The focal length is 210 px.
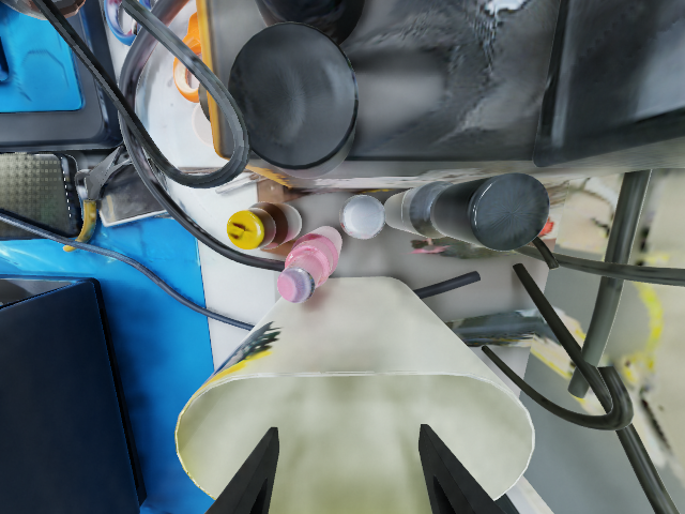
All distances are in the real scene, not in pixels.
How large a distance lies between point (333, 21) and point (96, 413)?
1.271ft

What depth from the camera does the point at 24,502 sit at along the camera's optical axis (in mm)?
161

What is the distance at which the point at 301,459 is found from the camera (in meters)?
0.126

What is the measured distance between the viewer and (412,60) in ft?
0.280

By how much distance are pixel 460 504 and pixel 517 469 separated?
64mm

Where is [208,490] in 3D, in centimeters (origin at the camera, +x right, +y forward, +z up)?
(-6.5, 10.3, -11.3)

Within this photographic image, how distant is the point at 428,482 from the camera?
82 mm

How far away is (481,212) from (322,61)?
6.9cm

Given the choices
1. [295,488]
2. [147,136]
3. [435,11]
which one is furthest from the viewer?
[295,488]

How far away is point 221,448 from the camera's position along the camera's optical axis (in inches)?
4.62

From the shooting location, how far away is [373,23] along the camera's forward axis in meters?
0.083

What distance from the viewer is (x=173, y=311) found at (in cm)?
24.0

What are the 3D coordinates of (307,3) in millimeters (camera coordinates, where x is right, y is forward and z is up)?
(-10, 64, 76)

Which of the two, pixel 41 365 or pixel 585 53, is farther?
pixel 41 365

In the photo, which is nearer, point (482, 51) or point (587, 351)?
point (482, 51)

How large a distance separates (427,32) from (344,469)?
21.5 cm

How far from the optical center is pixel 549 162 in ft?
0.278

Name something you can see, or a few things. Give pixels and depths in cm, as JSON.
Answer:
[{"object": "pink bottle", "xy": [328, 242], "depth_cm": 14.0}, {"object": "pliers", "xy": [109, 167], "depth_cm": 20.1}, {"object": "white capped bottle", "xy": [367, 211], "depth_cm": 13.5}]
